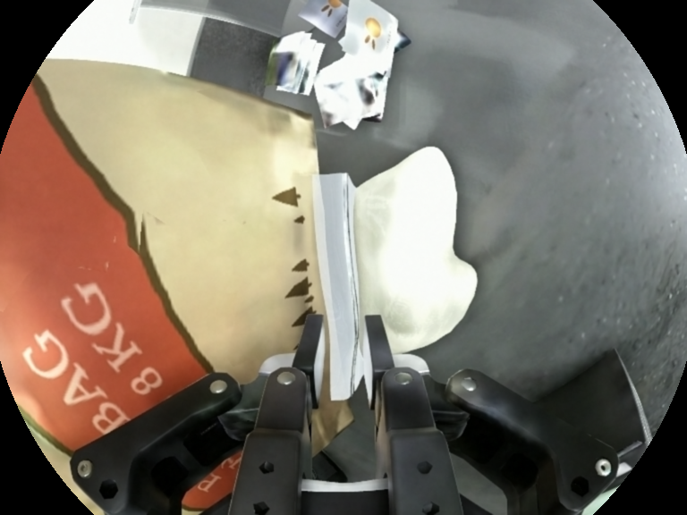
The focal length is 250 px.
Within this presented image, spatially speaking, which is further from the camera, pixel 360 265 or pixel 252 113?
pixel 360 265

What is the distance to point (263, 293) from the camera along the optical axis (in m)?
0.118

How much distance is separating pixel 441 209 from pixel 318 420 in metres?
0.175

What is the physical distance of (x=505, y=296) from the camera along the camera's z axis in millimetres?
141

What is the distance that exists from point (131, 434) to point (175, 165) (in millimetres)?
83

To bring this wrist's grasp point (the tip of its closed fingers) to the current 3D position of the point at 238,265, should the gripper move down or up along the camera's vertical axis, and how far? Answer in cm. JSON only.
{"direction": "up", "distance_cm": 3.1}

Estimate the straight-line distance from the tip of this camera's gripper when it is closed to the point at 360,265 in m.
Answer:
0.066

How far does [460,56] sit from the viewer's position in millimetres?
117

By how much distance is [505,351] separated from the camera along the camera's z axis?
5.71 inches

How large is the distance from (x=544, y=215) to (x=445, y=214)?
6.6cm

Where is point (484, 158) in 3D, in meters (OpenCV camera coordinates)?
(0.090, -0.063, 0.132)

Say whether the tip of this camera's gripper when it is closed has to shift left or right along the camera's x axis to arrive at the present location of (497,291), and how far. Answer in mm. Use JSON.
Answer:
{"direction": "right", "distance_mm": 105}

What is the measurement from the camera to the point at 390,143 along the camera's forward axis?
0.171 metres

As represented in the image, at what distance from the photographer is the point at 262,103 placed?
109 mm

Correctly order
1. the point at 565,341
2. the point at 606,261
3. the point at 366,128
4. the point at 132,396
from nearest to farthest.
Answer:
the point at 132,396 → the point at 606,261 → the point at 565,341 → the point at 366,128

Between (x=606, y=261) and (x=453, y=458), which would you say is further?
(x=453, y=458)

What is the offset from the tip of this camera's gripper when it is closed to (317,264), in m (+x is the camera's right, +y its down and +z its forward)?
(-0.017, -0.031, 0.047)

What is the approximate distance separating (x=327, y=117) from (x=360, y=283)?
13.5 centimetres

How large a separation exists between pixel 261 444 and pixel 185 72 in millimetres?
320

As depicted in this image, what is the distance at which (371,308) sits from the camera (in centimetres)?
16.5

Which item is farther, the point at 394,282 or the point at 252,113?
the point at 394,282

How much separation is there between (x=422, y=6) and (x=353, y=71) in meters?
0.086

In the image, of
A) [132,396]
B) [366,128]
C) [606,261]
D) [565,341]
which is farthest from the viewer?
[366,128]

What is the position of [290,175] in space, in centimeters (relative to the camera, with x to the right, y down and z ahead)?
(-2.9, -4.4, 12.7)

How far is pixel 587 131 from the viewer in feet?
0.267

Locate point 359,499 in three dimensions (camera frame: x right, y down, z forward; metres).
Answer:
(0.003, 0.045, 0.030)

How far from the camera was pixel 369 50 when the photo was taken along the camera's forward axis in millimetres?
129
